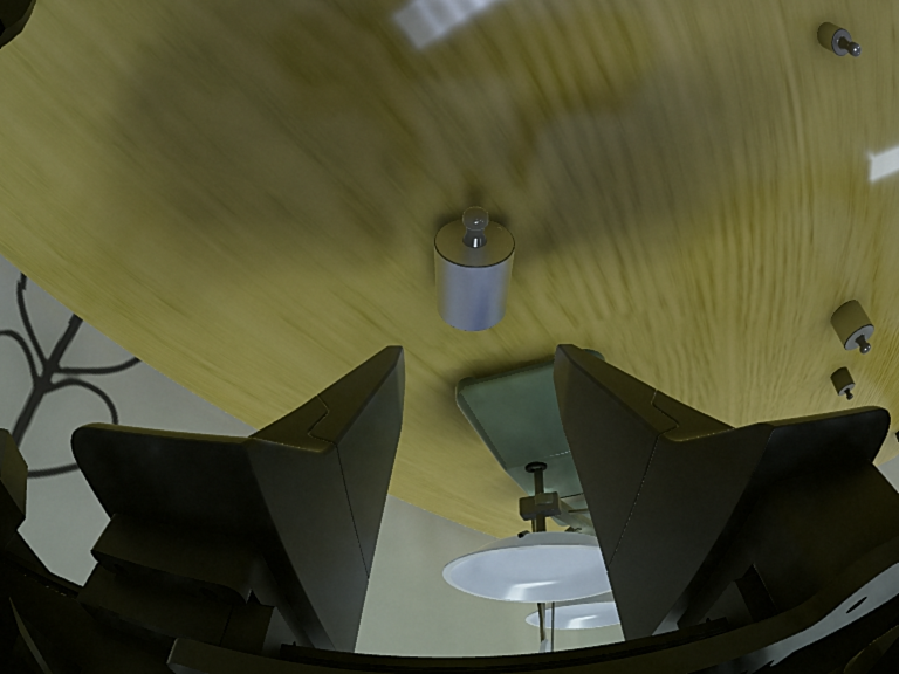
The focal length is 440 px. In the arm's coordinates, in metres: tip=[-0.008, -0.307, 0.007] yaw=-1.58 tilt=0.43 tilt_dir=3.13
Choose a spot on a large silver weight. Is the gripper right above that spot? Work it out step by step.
Large silver weight: pixel (471, 268)
Spot straight below the gripper: (476, 305)
Error right in the picture ≈ -0.002 m
Error up in the picture ≈ 0.014 m
Picture right, in the arm's axes = (cos(yaw), sin(yaw)) = (cos(-1.58), sin(-1.58)) = (-0.009, -1.000)
Picture up, in the arm's axes = (-sin(yaw), cos(yaw)) = (1.000, -0.009)
Move = error right * picture right + error up * picture up = -0.002 * (-0.009, -1.000) + 0.014 * (1.000, -0.009) = (0.014, 0.002) m
Goal = tip + move = (-0.008, -0.307) + (0.014, 0.002) = (0.006, -0.305) m
Distance to move = sqrt(0.014^2 + 0.002^2) = 0.014 m
Lined up (within 0.02 m)? 0.014 < 0.02, so yes
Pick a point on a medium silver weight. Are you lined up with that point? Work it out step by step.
Medium silver weight: pixel (859, 331)
Spot straight below the gripper: (476, 305)
Error right in the picture ≈ 0.191 m
Error up in the picture ≈ -0.021 m
Picture right, in the arm's axes = (cos(yaw), sin(yaw)) = (cos(-1.58), sin(-1.58)) = (-0.009, -1.000)
Picture up, in the arm's axes = (-sin(yaw), cos(yaw)) = (1.000, -0.009)
Move = error right * picture right + error up * picture up = 0.191 * (-0.009, -1.000) + (-0.021) * (1.000, -0.009) = (-0.023, -0.191) m
Goal = tip + move = (-0.008, -0.307) + (-0.023, -0.191) = (-0.031, -0.498) m
Distance to move = sqrt((-0.023)^2 + (-0.191)^2) = 0.192 m
Lined up (within 0.02 m)? 0.192 >= 0.02, so no
